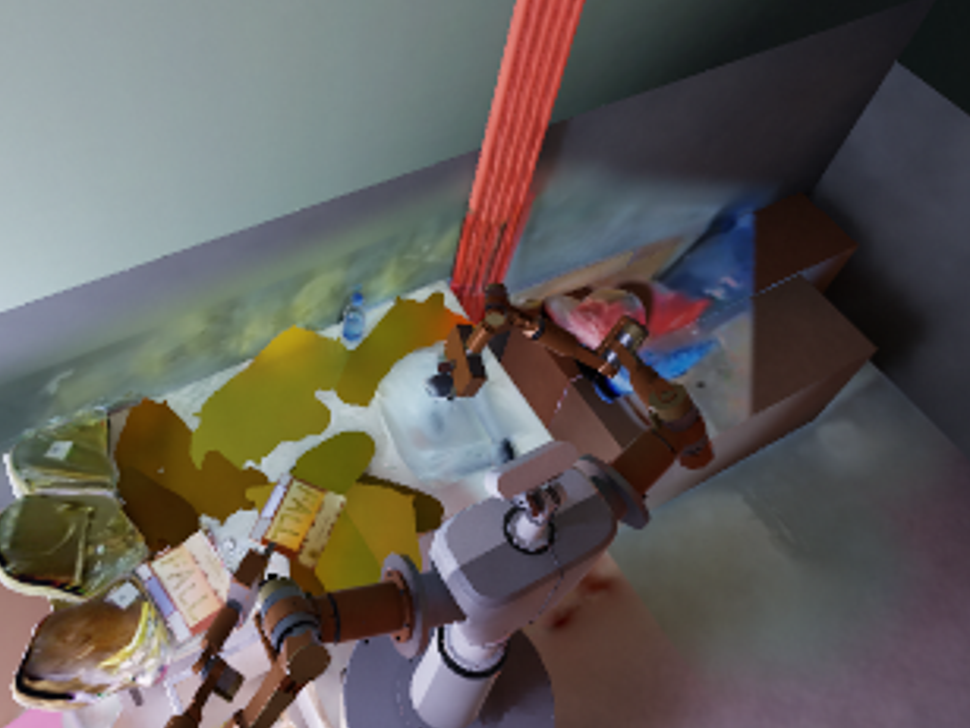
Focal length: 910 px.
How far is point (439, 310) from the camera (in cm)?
251.2
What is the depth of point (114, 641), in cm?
184.1
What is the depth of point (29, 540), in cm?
195.0
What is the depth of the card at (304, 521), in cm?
203.1
